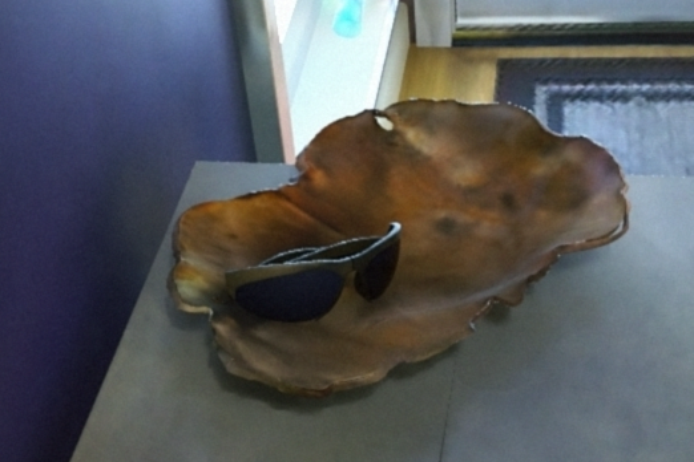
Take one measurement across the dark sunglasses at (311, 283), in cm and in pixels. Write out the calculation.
Physical size: about 11.1 cm
Opposite edges: (238, 303), (398, 260)
Size in the image = sqrt((398 - 238)^2 + (303 - 260)^2) = 166 px
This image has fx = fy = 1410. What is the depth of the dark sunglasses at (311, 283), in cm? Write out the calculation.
Depth = focal length * physical size / size in the image = 1410 * 11.1 / 166 = 94.3 cm
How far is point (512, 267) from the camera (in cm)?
90.9
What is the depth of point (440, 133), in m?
1.00
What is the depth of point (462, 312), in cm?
84.8
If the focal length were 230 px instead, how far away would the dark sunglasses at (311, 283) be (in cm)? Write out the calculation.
Depth = focal length * physical size / size in the image = 230 * 11.1 / 166 = 15.4 cm
